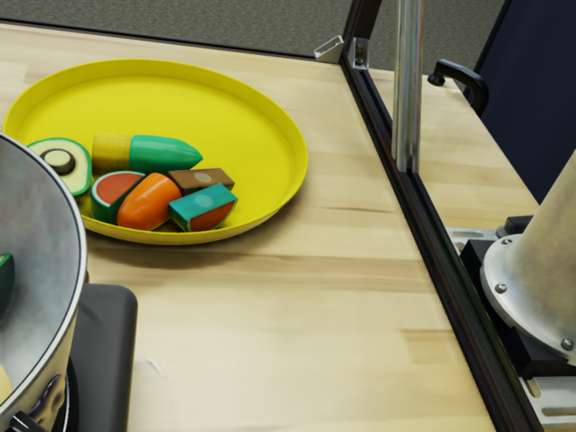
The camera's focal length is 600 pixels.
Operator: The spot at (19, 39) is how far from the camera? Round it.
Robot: Depth: 61 cm.
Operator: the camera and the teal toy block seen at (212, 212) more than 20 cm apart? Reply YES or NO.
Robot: YES
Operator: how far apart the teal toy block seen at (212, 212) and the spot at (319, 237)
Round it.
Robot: approx 9 cm
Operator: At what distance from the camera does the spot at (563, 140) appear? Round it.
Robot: That's 125 cm.
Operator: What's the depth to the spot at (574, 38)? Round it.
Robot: 126 cm, roughly.
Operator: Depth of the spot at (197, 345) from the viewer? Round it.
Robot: 38 cm from the camera.
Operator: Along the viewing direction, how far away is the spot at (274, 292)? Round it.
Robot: I'd say 43 cm.
